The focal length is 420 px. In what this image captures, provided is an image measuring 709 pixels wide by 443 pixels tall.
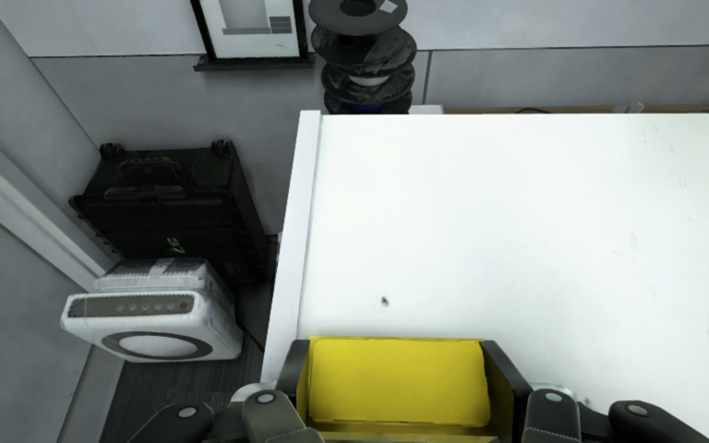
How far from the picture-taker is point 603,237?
0.203m

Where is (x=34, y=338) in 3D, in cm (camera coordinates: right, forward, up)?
(-100.8, 131.5, -36.8)

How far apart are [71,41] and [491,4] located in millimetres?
1080

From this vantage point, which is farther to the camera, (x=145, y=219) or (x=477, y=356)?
(x=145, y=219)

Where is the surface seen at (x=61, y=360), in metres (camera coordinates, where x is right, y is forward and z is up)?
(-1.004, 1.431, -0.476)

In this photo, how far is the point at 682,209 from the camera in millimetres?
212

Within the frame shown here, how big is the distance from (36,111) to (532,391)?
1.455 metres

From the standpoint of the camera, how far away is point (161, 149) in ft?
4.606

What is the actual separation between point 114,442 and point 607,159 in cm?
171.1

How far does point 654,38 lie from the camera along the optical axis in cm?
108.1

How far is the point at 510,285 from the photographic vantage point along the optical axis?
190 mm

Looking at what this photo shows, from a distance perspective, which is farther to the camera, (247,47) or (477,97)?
(477,97)

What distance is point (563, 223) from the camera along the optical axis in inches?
8.22

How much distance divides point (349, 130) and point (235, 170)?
122.6 centimetres

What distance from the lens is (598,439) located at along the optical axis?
10.2cm

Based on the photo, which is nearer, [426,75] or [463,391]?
[463,391]

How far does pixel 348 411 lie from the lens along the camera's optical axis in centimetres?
13.4
